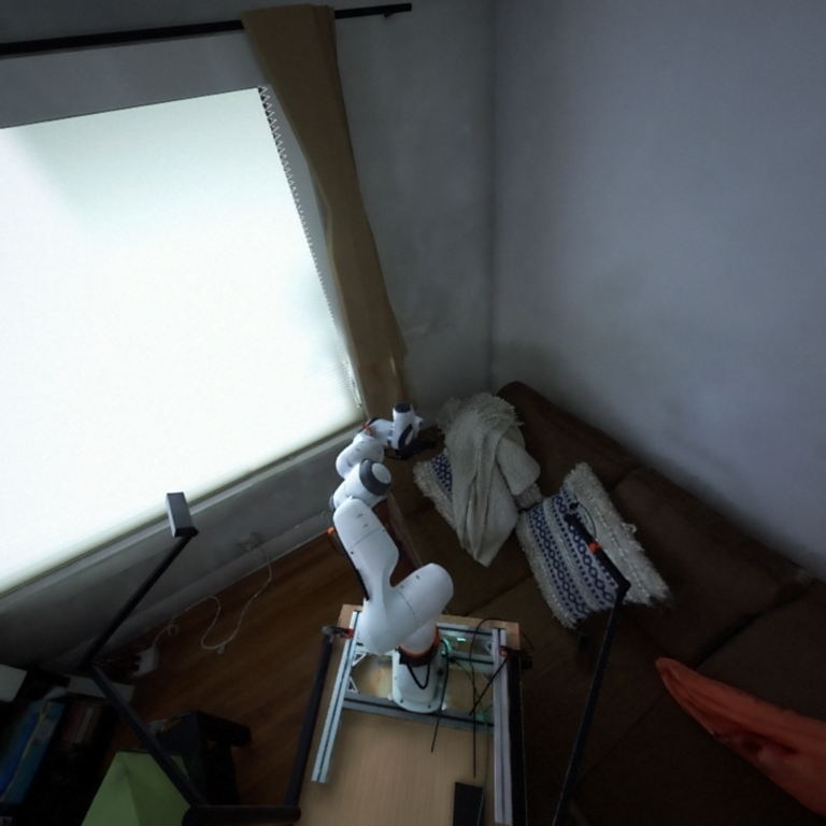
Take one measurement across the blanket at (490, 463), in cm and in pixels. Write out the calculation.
Actual span: about 69.1 cm
Edges: (477, 393), (506, 539)
Span in the image = sqrt((506 - 477)^2 + (539 - 393)^2) = 149 px
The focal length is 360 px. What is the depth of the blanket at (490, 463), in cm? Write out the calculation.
Distance = focal length * actual span / span in the image = 360 * 69.1 / 149 = 167.0 cm
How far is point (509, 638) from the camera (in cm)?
114.3
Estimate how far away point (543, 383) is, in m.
1.93
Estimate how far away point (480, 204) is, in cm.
165.1
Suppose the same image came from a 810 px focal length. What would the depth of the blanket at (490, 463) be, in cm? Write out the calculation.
Distance = focal length * actual span / span in the image = 810 * 69.1 / 149 = 375.6 cm
